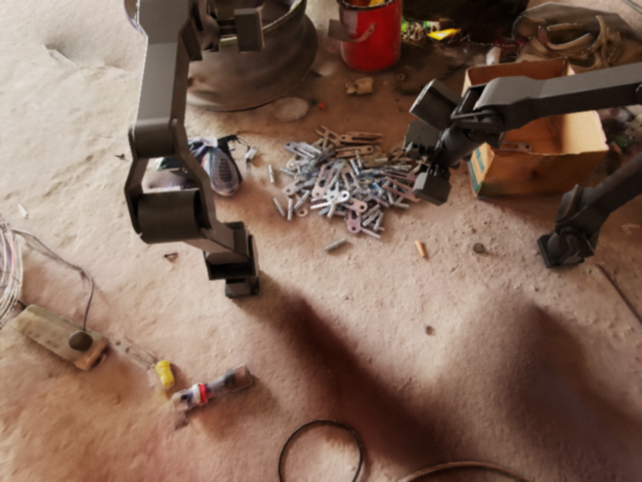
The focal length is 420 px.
> Range to the spot at pixel x=455, y=264, in centimetres?
About 82.6cm.
> camera distance: the spot at pixel x=606, y=283 less than the spot at pixel x=157, y=105? Answer yes or no.
No.
> Need depth of the yellow wrapper near x=450, y=34 from the camera. Report lengths in centimetres.
Approximately 108.7cm.
> Relative to the camera, is the spot at pixel x=368, y=74 farther off than the beige rectangular block near x=49, y=333? Answer yes or no.
Yes.
> the spot at pixel x=224, y=63 or the spot at pixel x=481, y=415 nearer to camera
Pretty sure it's the spot at pixel x=481, y=415.
> Guess how far the spot at pixel x=504, y=94 is from the lens. Report lengths in centimetres.
Estimated at 58.4cm.
